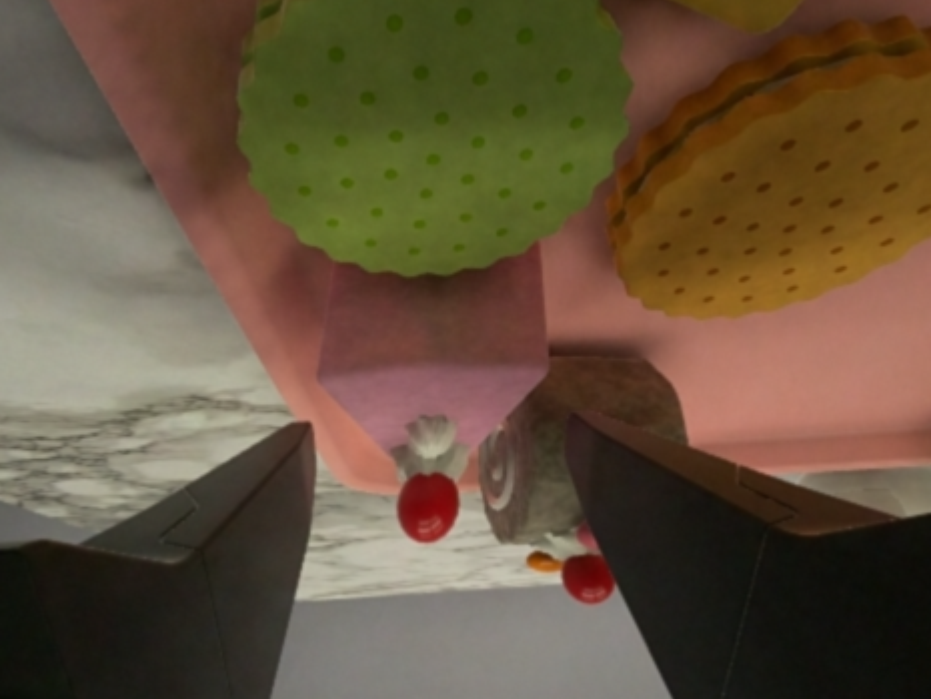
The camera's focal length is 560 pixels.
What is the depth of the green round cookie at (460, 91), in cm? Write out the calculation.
True size ≈ 4.3 cm
Edges: (238, 91), (632, 91)
Apparent size = 632 - 238 = 394 px
Depth = focal length * true size / apparent size = 560 * 4.3 / 394 = 6.1 cm
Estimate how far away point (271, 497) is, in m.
0.08
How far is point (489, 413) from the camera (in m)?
0.10
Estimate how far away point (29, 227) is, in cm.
9.8
